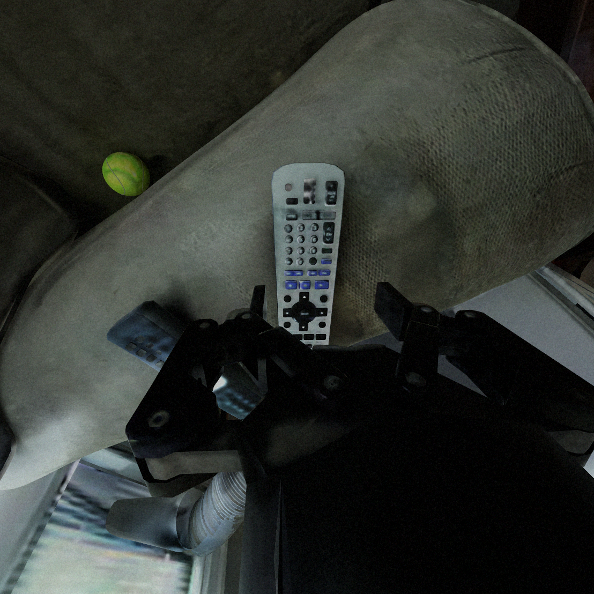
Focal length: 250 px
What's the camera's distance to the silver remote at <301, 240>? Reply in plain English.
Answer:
Depth: 0.183 m.
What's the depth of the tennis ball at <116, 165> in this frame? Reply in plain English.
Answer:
I'd estimate 0.339 m.
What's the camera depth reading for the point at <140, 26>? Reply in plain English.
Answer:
Its depth is about 0.280 m.
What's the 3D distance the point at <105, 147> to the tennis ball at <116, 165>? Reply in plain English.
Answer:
Roughly 0.062 m in a straight line.
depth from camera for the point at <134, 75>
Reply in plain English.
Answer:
The point at <134, 75> sits about 0.310 m away.
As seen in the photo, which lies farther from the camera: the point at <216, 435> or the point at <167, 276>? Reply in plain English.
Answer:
The point at <167, 276>, by depth.
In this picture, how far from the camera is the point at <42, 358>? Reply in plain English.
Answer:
About 0.282 m.
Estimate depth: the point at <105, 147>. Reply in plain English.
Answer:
0.365 m.
